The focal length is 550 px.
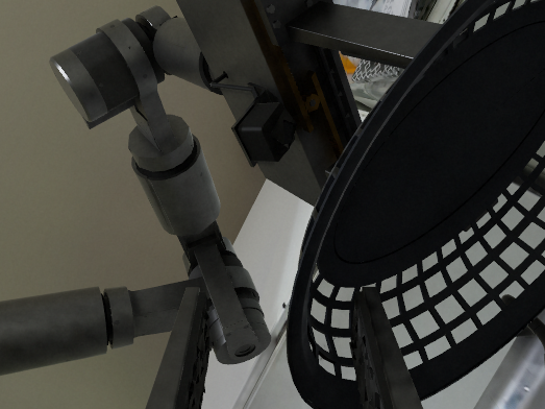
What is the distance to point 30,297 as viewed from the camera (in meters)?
0.57

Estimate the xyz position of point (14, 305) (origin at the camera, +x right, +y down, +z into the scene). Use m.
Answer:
(-0.258, 0.100, 0.555)

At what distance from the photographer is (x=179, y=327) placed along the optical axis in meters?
0.15

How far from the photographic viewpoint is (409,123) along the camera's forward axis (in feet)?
0.69

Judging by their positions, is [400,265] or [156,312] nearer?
[400,265]

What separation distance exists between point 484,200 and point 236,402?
1.00 metres

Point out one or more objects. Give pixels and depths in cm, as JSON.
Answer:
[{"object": "black oval basket", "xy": [455, 130], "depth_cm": 22.7}]

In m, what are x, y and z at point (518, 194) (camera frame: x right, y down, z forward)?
(0.116, -0.005, 0.259)

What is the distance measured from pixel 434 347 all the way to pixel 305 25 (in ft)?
3.44

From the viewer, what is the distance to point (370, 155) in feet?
0.67

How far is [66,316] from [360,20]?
44.6 centimetres

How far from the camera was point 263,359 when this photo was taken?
1.13 metres

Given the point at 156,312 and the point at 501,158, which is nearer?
the point at 501,158

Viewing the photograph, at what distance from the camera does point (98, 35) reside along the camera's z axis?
44.3 centimetres

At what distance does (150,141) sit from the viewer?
20.77 inches

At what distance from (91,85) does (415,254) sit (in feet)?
0.99

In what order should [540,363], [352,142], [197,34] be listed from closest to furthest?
[352,142] → [197,34] → [540,363]

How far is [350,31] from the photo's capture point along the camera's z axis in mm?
236
